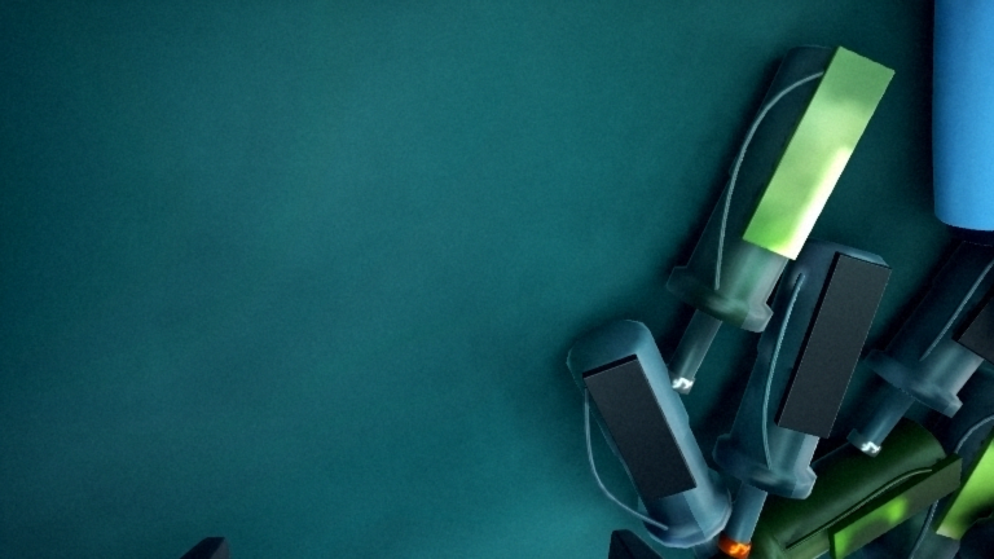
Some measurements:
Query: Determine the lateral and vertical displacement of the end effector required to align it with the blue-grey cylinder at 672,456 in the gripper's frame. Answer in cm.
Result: Right by 6.8 cm, down by 4.4 cm.
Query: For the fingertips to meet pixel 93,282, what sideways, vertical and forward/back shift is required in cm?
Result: Left by 8.7 cm, up by 1.0 cm, forward by 9.1 cm.
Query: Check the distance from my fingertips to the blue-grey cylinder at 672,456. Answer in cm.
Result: 11.3 cm.
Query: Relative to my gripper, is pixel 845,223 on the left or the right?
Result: Right.
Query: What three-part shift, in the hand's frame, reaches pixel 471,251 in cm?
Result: Right by 1.2 cm, up by 1.2 cm, forward by 10.2 cm.
